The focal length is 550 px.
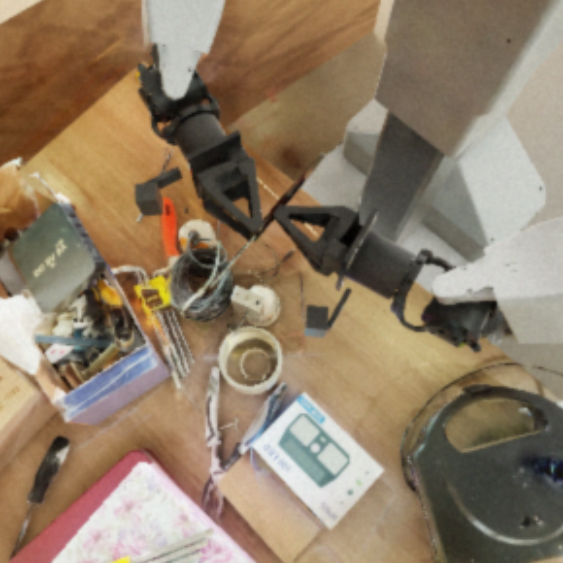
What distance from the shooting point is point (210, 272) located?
2.708 feet

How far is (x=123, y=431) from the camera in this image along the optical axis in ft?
2.537

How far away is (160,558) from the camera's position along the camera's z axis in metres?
0.602

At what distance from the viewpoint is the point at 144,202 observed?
613mm

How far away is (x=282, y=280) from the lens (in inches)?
33.18

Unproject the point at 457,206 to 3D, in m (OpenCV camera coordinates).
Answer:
(0.401, -0.173, 1.277)

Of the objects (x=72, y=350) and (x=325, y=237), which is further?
(x=72, y=350)

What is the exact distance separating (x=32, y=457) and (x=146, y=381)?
202 mm

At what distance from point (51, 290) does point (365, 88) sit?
141.0 centimetres

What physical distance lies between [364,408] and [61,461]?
42.5cm

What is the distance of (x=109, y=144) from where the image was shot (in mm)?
912

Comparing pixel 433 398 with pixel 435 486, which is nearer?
pixel 435 486

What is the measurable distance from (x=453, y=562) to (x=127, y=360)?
0.461m

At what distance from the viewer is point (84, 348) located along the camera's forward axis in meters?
0.785

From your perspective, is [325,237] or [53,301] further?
[53,301]

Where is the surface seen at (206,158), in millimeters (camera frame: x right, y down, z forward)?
(-84, -139, 609)

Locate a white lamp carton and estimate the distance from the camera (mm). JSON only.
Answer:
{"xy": [319, 466], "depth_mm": 704}

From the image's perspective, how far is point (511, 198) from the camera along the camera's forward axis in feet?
4.209
